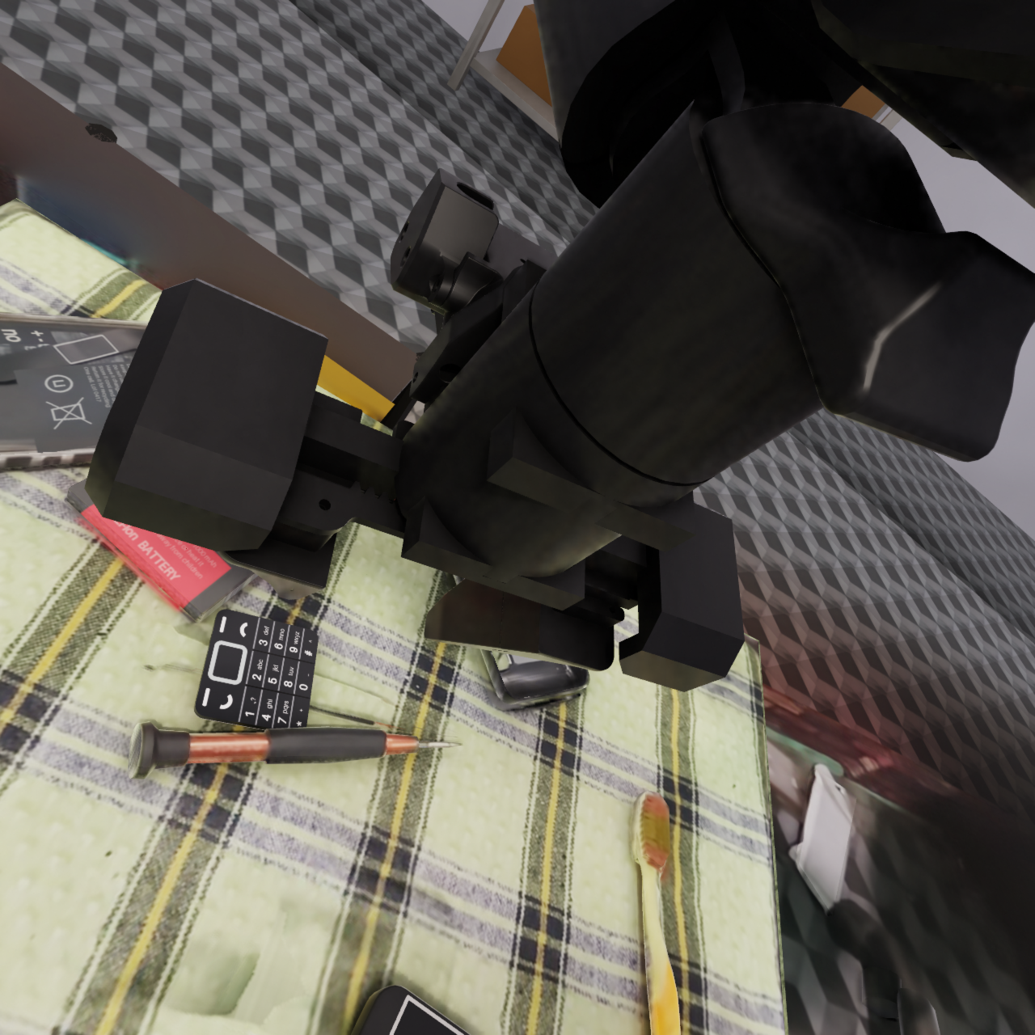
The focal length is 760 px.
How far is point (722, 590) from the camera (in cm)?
23.7
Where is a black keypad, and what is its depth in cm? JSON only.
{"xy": [272, 686], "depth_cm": 29.9}
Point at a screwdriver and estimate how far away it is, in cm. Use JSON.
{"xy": [325, 749], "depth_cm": 28.8}
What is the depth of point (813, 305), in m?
0.11
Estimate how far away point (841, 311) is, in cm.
10.3
